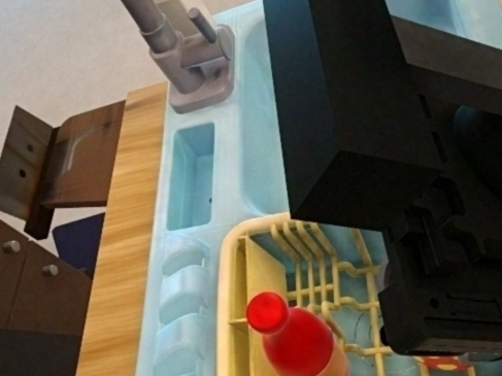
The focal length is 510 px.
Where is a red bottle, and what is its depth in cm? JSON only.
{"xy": [296, 351], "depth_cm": 23.1}
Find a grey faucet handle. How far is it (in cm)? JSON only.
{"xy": [197, 16], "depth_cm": 34.1}
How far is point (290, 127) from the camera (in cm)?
12.6
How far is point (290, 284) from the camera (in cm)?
36.4
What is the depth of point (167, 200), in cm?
37.1
